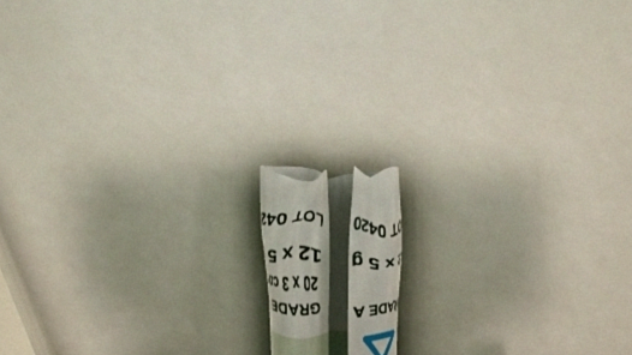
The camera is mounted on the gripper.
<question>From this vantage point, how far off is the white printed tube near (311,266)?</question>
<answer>I'd say 17.9 cm.</answer>
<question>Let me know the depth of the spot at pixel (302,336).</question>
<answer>Somewhere near 17.9 cm.</answer>
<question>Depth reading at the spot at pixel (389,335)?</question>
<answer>Approximately 18.0 cm.</answer>
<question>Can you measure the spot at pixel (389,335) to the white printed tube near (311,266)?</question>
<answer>They're about 2.1 cm apart.</answer>
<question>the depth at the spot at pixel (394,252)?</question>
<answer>About 17.7 cm from the camera.</answer>
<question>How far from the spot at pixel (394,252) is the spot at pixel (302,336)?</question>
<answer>I'd say 2.5 cm.</answer>
